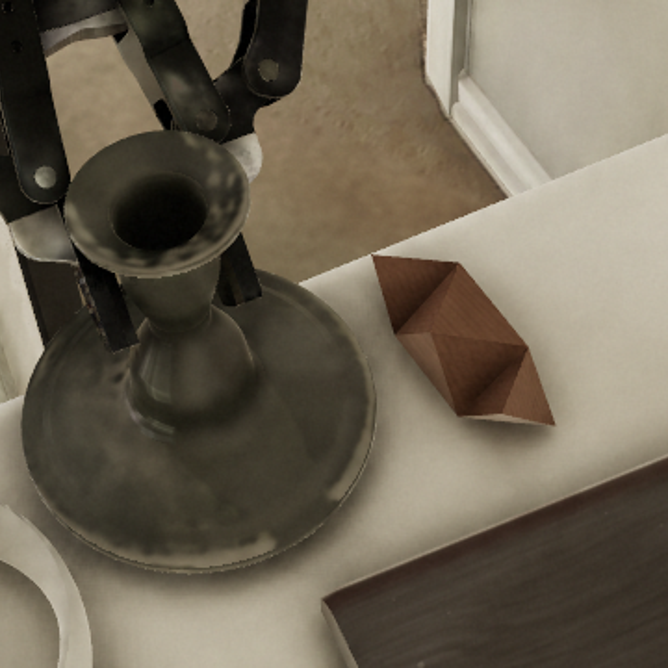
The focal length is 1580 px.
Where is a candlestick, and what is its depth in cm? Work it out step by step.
Pixel: (134, 435)
Edge pixels: (60, 328), (376, 394)
Size in pixels = √((376 - 60)² + (394 - 328)²) = 323 px
Actual size ≈ 9.0 cm
Depth = focal length × actual size / size in pixels = 1580 × 9.0 / 323 = 44.0 cm
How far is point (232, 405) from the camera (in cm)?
40.1
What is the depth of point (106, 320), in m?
0.371
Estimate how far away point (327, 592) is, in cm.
38.8
